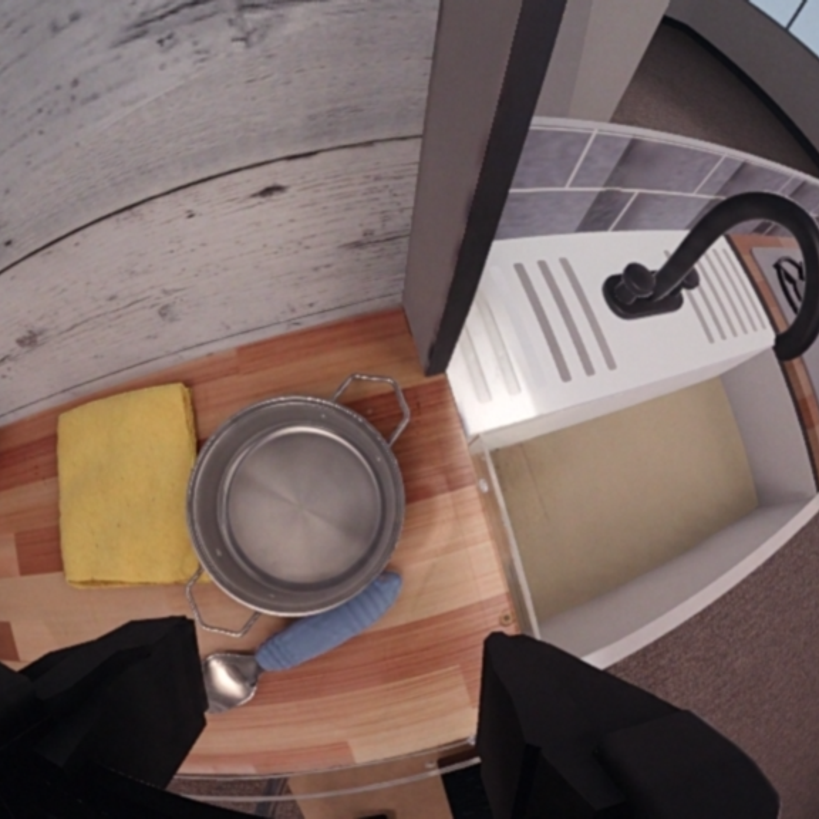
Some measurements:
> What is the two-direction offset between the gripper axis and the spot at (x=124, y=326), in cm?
12.1 cm to the left and 9.9 cm up
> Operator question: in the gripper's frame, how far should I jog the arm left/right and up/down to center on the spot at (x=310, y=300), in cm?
3.4 cm to the left and 11.9 cm up
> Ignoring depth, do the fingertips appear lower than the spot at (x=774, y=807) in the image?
no
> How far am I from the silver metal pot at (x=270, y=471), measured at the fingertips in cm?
~15.3 cm
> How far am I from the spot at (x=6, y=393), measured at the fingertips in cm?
~25.5 cm
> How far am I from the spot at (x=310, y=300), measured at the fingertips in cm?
~17.9 cm
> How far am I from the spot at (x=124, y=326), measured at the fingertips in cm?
~18.2 cm
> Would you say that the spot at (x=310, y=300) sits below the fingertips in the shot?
no
